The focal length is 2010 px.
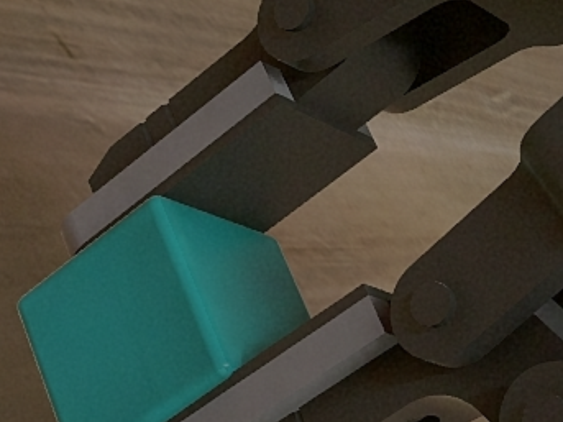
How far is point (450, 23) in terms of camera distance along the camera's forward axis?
0.25m

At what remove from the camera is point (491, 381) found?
0.22 metres

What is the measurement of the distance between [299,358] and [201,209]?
0.103 feet

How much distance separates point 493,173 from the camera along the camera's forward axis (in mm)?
586

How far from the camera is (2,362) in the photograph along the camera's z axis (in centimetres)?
32.8

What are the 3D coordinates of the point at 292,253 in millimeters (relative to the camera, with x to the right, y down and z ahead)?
(3, 9, 444)

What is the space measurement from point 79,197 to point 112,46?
2.40 inches

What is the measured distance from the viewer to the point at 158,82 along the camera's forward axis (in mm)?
441

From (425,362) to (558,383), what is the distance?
0.02 metres

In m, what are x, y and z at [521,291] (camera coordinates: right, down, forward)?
(0.025, 0.009, 0.215)

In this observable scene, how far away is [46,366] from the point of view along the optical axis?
25.0 cm

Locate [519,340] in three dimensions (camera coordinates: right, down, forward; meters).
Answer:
(0.026, 0.014, 0.219)

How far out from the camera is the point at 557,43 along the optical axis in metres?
0.25

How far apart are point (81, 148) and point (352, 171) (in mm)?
120

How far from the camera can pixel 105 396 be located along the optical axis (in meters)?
0.24

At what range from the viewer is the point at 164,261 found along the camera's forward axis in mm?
242
